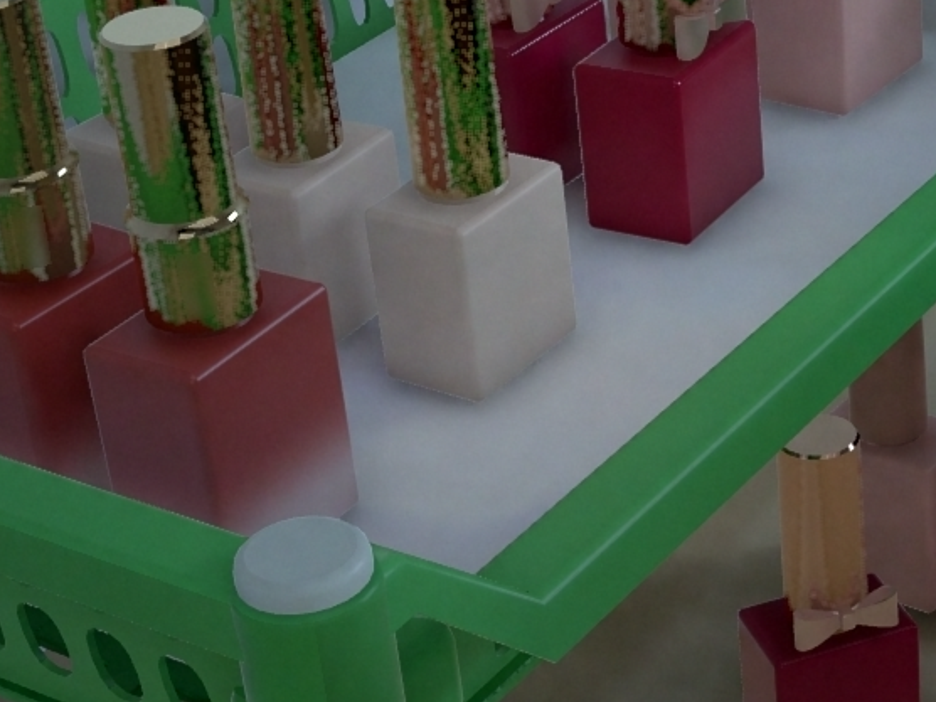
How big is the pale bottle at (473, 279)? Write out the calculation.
Real size ≈ 3.4 cm
Edge pixels: (375, 294), (570, 266)
Size in pixels = √((570 − 375)² + (294 − 266)²) = 197 px
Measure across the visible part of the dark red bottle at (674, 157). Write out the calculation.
Real size ≈ 3.5 cm
Edge pixels: (664, 52), (683, 245)
Size in pixels = √((683 − 664)² + (245 − 52)²) = 194 px
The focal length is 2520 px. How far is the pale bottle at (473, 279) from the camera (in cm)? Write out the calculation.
Depth = focal length × real size ÷ size in pixels = 2520 × 3.4 ÷ 197 = 43.5 cm
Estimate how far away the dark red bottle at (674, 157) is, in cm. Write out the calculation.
Depth = focal length × real size ÷ size in pixels = 2520 × 3.5 ÷ 194 = 45.5 cm
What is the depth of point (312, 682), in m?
0.29
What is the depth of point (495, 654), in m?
0.35
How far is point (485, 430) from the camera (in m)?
0.41
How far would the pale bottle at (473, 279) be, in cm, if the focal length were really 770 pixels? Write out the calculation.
Depth = focal length × real size ÷ size in pixels = 770 × 3.4 ÷ 197 = 13.3 cm
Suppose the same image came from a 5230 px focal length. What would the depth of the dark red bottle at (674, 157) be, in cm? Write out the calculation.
Depth = focal length × real size ÷ size in pixels = 5230 × 3.5 ÷ 194 = 94.4 cm
